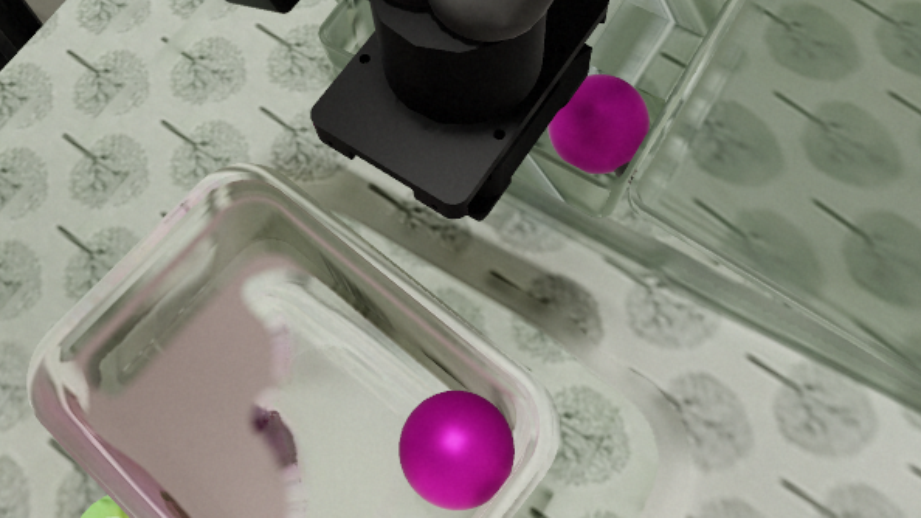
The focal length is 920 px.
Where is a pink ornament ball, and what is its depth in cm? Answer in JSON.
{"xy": [453, 461], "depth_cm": 41.8}
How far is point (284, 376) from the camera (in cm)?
49.6
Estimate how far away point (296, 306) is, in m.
0.51
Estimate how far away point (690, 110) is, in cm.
51.2
